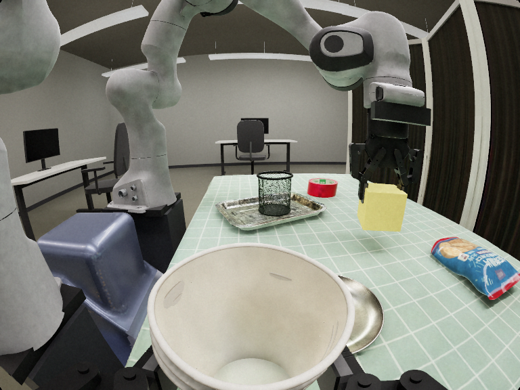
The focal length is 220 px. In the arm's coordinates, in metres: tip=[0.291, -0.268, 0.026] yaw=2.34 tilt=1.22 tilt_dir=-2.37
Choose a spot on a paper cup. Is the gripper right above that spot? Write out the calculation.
Paper cup: at (227, 307)
Where the gripper would land: (251, 378)
Gap right in the image ~ -0.012 m
Gap up in the image ~ 0.017 m
Image right, in the arm's axes = (cos(yaw), sin(yaw)) = (cos(2.34), sin(2.34)) = (-0.696, 0.718)
Image up, in the arm's axes = (-sin(yaw), cos(yaw)) = (-0.718, -0.696)
Move = gap right * image right + gap up * image up = -0.012 * (-0.696, 0.718) + 0.017 * (-0.718, -0.696) = (-0.004, -0.020) m
Goal = tip + move = (0.291, -0.268) + (-0.004, -0.020) = (0.287, -0.288) m
Distance to move = sqrt((-0.004)**2 + (-0.020)**2) = 0.02040 m
Lined up (within 0.02 m)? 0.02040 >= 0.02, so no
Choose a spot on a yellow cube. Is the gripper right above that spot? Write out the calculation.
Yellow cube: at (386, 203)
Where the gripper would land: (251, 378)
Gap right in the image ~ 0.215 m
Gap up in the image ~ 0.244 m
Image right, in the arm's axes = (cos(yaw), sin(yaw)) = (cos(2.34), sin(2.34)) = (-0.696, 0.718)
Image up, in the arm's axes = (-sin(yaw), cos(yaw)) = (-0.718, -0.696)
Move = gap right * image right + gap up * image up = 0.215 * (-0.696, 0.718) + 0.244 * (-0.718, -0.696) = (-0.325, -0.015) m
Goal = tip + move = (0.291, -0.268) + (-0.325, -0.015) = (-0.034, -0.283) m
Distance to move = sqrt((-0.325)**2 + (-0.015)**2) = 0.325 m
Lined up (within 0.02 m)? 0.325 >= 0.02, so no
